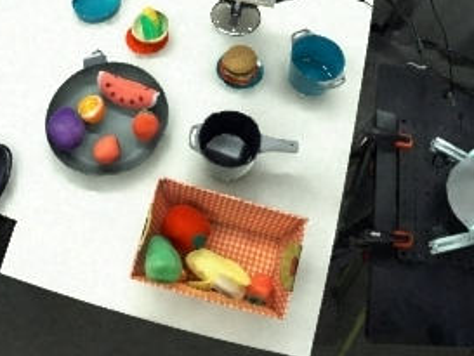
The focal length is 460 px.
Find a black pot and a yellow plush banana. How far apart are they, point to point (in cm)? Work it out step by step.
Black pot: at (221, 139), depth ~ 91.0 cm
Yellow plush banana: at (235, 276), depth ~ 76.5 cm
Gap across the image ~ 25.1 cm
Depth gap = 91.0 - 76.5 = 14.5 cm
Straight-line distance = sqrt(gap across the image**2 + depth gap**2) = sqrt(25.1**2 + 14.5**2) = 29.0 cm
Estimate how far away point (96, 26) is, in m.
0.941
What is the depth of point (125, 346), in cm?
147.7
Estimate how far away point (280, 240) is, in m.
0.866
